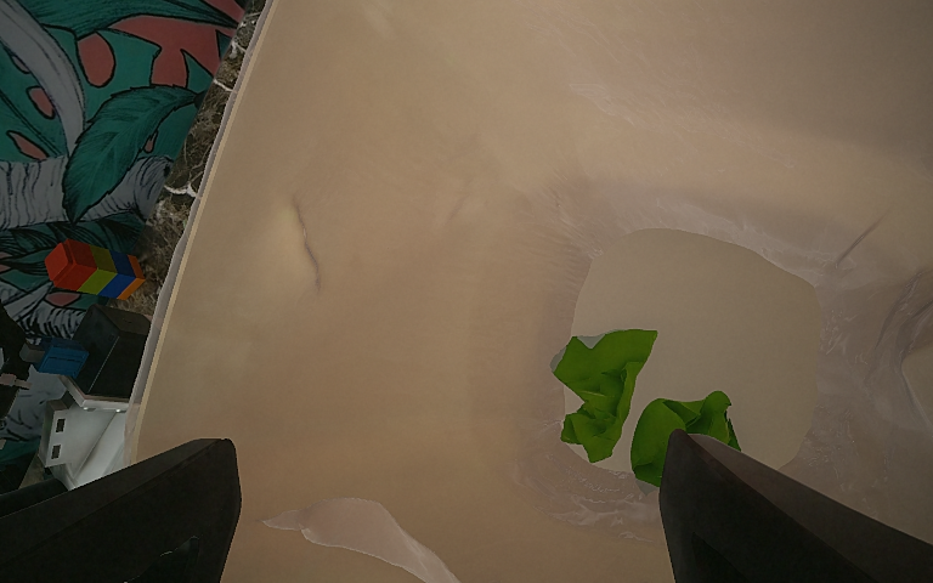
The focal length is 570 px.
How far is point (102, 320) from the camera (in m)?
0.24
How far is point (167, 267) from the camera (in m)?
0.55
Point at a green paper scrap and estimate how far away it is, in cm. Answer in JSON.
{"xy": [610, 401], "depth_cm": 31.7}
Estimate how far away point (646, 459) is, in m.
0.31
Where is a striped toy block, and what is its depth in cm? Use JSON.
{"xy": [101, 272], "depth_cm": 52.4}
